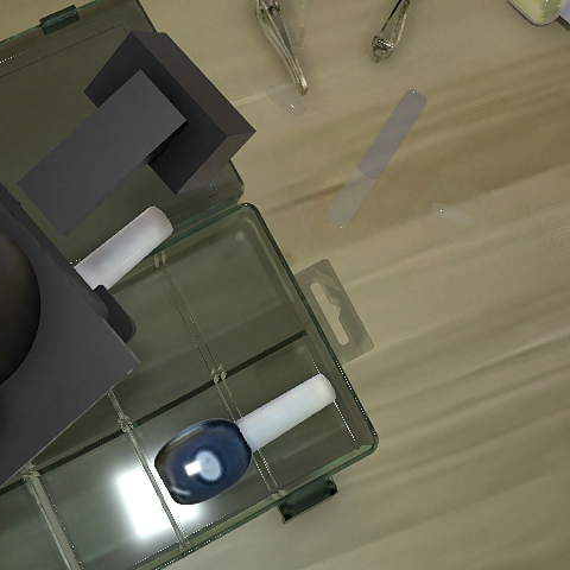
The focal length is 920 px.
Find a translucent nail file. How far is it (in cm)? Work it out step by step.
Pixel: (405, 113)
Opposite edges: (333, 224), (419, 92)
Apparent size = sqrt((419 - 333)**2 + (224 - 92)**2) = 158 px
Physical size ~ 8.4 cm
Depth = focal length * physical size / apparent size = 920 * 8.4 / 158 = 48.9 cm
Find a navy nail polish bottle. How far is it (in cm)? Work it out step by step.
Pixel: (179, 463)
Opposite edges: (164, 483), (244, 437)
Apparent size = sqrt((244 - 164)**2 + (483 - 437)**2) = 92 px
Physical size ~ 4.2 cm
Depth = focal length * physical size / apparent size = 920 * 4.2 / 92 = 42.0 cm
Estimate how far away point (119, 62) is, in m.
0.27
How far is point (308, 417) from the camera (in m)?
0.43
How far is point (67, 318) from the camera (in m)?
0.27
